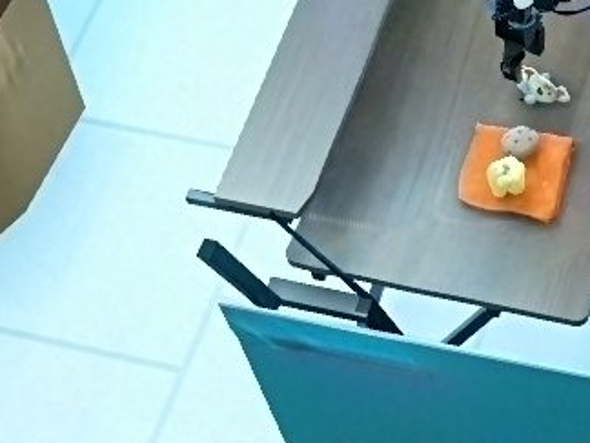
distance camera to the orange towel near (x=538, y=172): 3.04 m
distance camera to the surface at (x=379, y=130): 3.14 m
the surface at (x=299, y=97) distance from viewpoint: 3.04 m
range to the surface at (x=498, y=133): 3.09 m
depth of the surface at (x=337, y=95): 3.03 m
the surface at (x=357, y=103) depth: 3.18 m
